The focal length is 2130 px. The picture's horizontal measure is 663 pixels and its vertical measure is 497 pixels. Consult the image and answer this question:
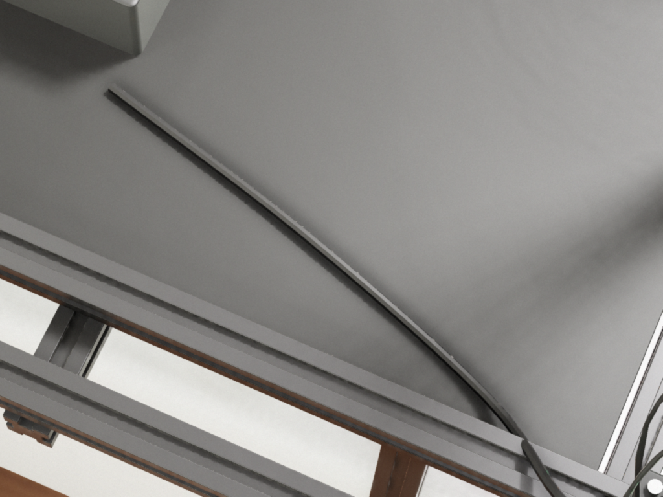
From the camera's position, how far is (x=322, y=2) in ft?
4.446

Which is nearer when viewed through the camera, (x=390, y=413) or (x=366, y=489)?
(x=390, y=413)

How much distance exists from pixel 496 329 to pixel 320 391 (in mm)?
120

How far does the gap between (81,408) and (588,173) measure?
1.132 feet

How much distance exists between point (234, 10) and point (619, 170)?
0.262 meters

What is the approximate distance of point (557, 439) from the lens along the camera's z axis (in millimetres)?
1262

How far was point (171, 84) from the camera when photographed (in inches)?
52.41

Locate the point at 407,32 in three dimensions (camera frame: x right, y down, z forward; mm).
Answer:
(48, -137, 1350)

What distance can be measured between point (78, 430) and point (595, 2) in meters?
0.431

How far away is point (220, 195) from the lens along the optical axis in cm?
130.7

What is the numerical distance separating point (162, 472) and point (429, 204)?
9.23 inches

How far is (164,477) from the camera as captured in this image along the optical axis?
124.5 centimetres

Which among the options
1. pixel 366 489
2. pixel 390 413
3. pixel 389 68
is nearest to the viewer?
pixel 390 413

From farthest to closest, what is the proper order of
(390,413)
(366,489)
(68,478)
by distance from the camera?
(68,478) → (366,489) → (390,413)

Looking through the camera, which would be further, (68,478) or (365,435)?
(68,478)

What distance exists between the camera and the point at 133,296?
1.263 m

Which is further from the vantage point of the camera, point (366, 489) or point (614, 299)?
point (366, 489)

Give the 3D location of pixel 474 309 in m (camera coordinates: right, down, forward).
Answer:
(0.086, 0.037, 1.288)

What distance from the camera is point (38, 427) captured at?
1259 millimetres

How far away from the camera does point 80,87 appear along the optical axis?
1.328 meters

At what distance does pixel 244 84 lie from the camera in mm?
1333

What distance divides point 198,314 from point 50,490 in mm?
800

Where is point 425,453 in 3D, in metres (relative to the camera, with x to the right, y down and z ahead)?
(0.055, 0.119, 1.238)
